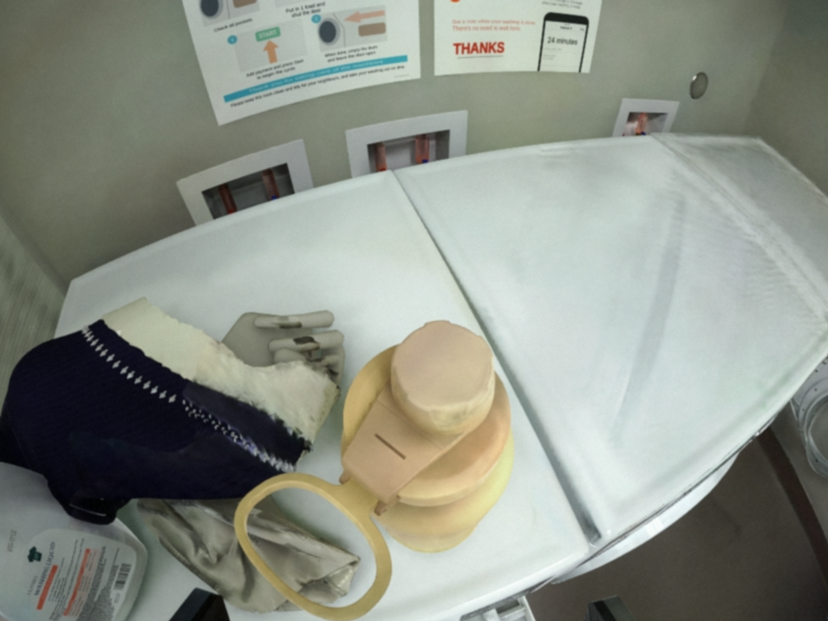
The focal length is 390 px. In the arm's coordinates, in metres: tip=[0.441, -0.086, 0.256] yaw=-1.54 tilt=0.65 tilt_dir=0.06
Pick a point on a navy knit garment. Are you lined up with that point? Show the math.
Navy knit garment: at (73, 424)
Where the gripper would land if lowered straight down: (422, 581)
Error right in the picture ≈ -0.287 m
Error up in the picture ≈ 0.079 m
Picture right, in the arm's axes = (cos(yaw), sin(yaw)) = (cos(-1.54), sin(-1.54)) = (0.031, -1.000)
Picture up, in the arm's axes = (-sin(yaw), cos(yaw)) = (1.000, 0.031)
Move = error right * picture right + error up * picture up = -0.287 * (0.031, -1.000) + 0.079 * (1.000, 0.031) = (0.070, 0.289) m
Target = tip + move = (0.441, -0.086) + (0.070, 0.289) = (0.511, 0.203) m
Length of the move = sqrt(0.070^2 + 0.289^2) = 0.297 m
Lined up (within 0.02 m)? 0.297 >= 0.02, so no
